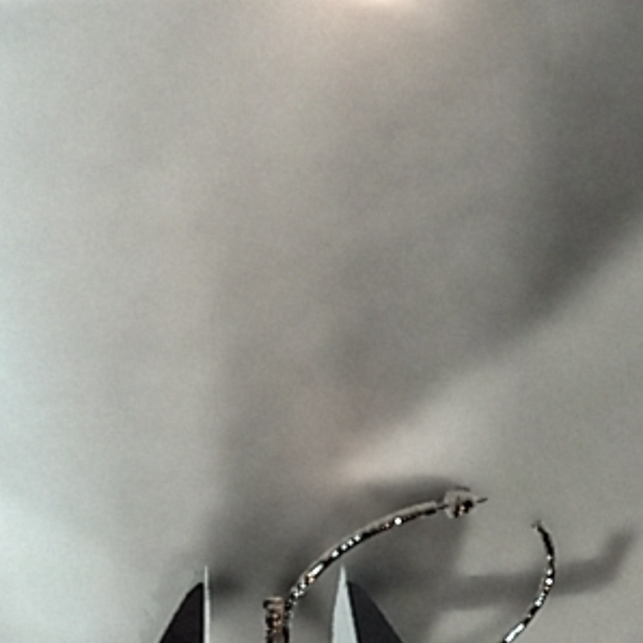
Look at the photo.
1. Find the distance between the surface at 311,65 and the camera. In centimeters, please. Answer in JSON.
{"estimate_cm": 7.6}
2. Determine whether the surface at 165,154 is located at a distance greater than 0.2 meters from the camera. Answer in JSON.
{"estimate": false}
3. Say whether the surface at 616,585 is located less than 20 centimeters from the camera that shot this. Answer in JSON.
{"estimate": true}
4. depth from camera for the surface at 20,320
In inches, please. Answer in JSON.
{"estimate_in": 3.5}
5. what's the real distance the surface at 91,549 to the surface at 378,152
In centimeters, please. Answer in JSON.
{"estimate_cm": 8.1}
